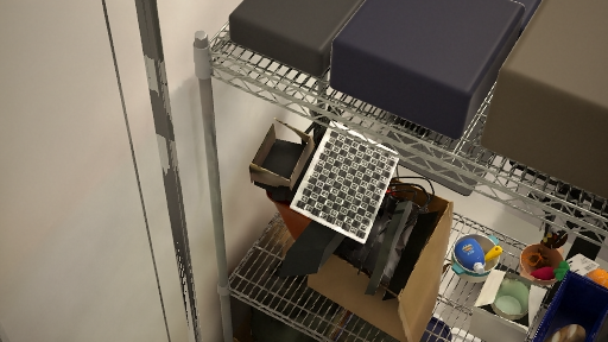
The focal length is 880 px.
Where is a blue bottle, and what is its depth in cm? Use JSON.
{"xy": [473, 260], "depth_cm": 229.4}
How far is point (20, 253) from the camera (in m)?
1.466
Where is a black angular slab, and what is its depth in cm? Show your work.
Position in the image: (298, 263)
Opposite edges: (294, 242), (323, 264)
Span in the image = sqrt((323 - 294)**2 + (264 - 242)**2) = 36 px
Actual span ~ 8.8 cm
Depth = focal length * actual span / span in the image = 880 * 8.8 / 36 = 215.1 cm
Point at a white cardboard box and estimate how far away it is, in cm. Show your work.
Position in the image: (480, 323)
Opposite edges: (478, 297), (532, 321)
Span in the image = sqrt((532 - 478)**2 + (321 - 297)**2) = 59 px
Actual span ~ 13.8 cm
Depth = focal length * actual span / span in the image = 880 * 13.8 / 59 = 205.8 cm
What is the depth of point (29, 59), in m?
1.286
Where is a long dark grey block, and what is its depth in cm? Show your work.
Position in the image: (401, 220)
Opposite edges: (366, 294), (407, 200)
Span in the image = sqrt((407 - 366)**2 + (294 - 200)**2) = 103 px
Actual span ~ 24.7 cm
Depth = focal length * actual span / span in the image = 880 * 24.7 / 103 = 211.0 cm
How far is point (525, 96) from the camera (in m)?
1.379
